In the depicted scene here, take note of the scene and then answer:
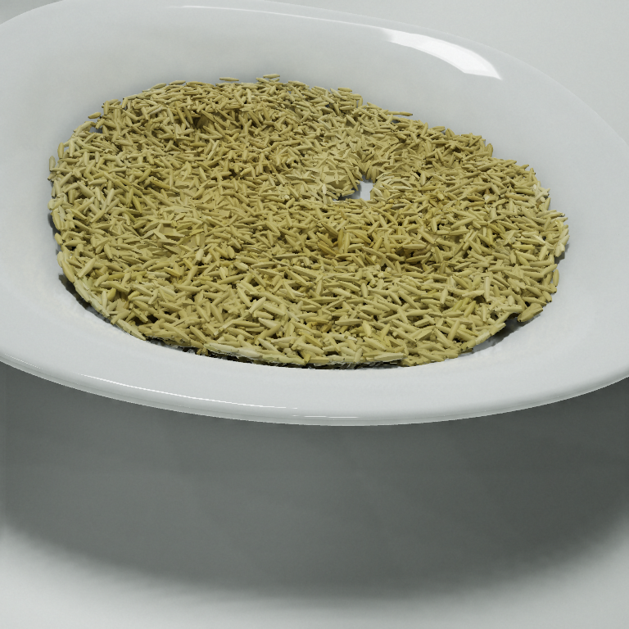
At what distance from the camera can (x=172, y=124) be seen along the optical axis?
0.236 metres

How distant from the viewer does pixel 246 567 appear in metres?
0.136

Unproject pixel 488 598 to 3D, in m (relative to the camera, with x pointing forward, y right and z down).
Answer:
(0.139, 0.037, 0.060)

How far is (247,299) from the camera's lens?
0.163 m

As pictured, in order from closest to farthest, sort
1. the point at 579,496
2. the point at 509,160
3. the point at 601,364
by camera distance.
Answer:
the point at 601,364 → the point at 579,496 → the point at 509,160

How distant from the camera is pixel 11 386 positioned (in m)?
0.162

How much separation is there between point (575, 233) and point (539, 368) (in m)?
0.077

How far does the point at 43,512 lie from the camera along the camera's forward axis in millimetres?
139

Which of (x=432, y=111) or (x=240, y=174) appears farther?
(x=432, y=111)

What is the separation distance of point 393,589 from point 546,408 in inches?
2.79

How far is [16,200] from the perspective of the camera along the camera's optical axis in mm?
177

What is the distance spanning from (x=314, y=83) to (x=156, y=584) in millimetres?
203

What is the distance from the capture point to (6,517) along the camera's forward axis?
13.8 cm

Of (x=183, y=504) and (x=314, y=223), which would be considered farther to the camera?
(x=314, y=223)

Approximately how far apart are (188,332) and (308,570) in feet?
0.196

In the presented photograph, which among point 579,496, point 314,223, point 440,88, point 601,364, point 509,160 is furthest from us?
point 440,88

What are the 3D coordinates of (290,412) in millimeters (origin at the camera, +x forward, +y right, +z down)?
(117, -4, 17)

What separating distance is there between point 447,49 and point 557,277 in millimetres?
125

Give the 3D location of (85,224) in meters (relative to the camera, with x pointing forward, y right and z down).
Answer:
(0.191, -0.066, -0.026)

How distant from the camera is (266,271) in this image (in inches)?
6.80

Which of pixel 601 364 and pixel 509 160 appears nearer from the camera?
pixel 601 364

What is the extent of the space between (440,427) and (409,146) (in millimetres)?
123

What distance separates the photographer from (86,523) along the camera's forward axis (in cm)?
13.9
